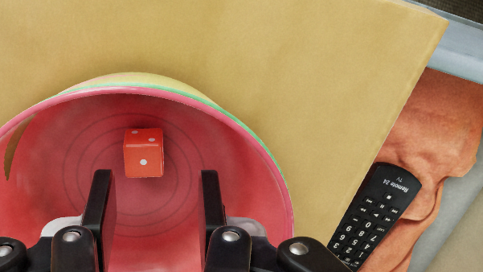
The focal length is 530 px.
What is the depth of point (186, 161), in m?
0.226
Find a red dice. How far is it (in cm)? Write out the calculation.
Location: (149, 162)
Opposite edges: (142, 128), (144, 176)
Apparent size = √((144 - 142)² + (176 - 128)²) = 48 px
True size ≈ 2.0 cm
Distance from the camera = focal length · true size / apparent size = 530 · 2.0 / 48 = 22.1 cm
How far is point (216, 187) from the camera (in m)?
0.179
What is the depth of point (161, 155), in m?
0.206
